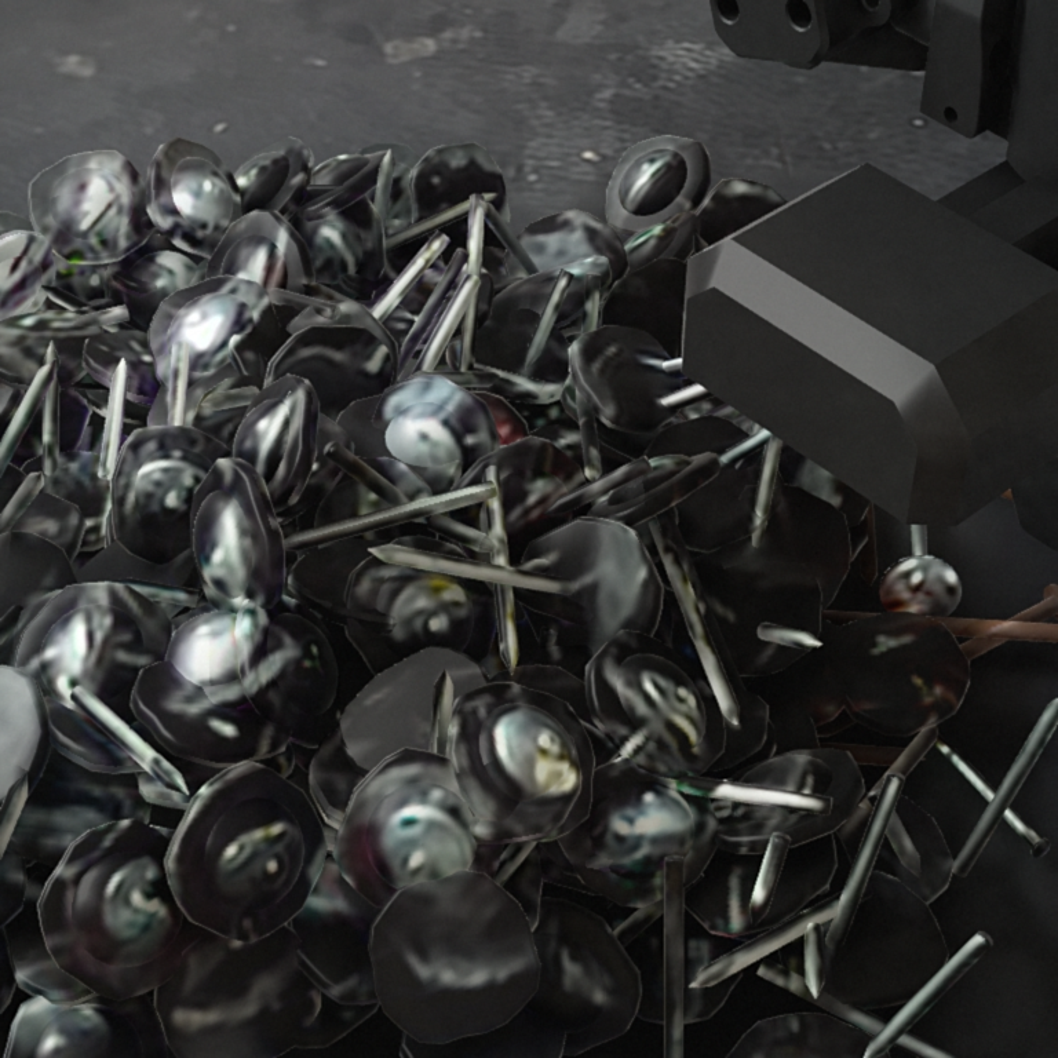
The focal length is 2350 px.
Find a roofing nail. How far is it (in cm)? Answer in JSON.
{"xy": [223, 310], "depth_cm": 46.3}
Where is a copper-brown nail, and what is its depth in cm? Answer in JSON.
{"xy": [1043, 628], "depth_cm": 45.6}
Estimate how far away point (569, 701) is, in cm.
39.4
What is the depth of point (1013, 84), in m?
0.408
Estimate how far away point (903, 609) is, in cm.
46.5
